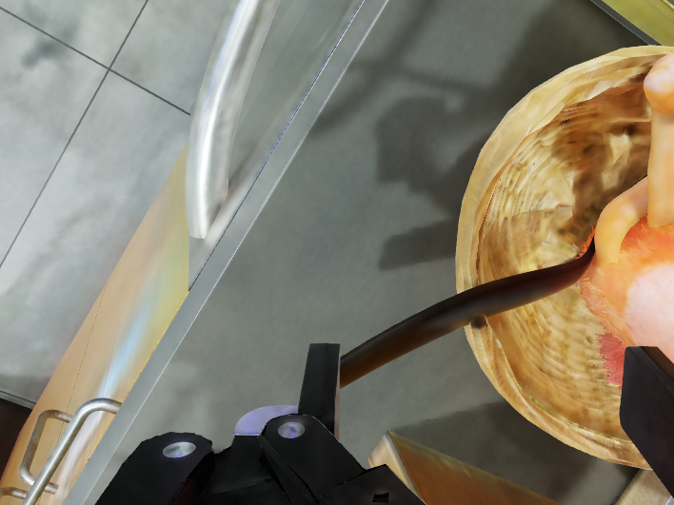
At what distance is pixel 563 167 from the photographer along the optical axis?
0.995 feet

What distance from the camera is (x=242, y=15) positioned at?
1.092ft

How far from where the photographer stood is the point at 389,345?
231 mm

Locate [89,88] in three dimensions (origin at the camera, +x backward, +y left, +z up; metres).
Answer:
(-1.050, 0.399, 0.265)

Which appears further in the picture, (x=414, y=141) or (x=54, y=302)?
(x=54, y=302)

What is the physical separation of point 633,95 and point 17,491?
644 millimetres

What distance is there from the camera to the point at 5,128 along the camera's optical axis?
1.045 meters

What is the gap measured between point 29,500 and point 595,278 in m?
0.372

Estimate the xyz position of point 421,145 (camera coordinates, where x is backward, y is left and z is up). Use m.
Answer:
(-0.296, -0.039, 0.050)

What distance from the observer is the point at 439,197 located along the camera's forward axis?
307 millimetres

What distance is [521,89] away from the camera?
0.297m

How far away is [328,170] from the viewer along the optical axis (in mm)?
291

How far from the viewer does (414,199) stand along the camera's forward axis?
0.305 meters

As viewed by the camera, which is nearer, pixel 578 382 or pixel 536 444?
pixel 578 382

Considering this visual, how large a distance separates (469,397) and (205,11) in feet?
2.903

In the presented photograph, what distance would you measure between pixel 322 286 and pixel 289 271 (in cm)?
1.8

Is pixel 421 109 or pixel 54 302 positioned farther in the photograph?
pixel 54 302

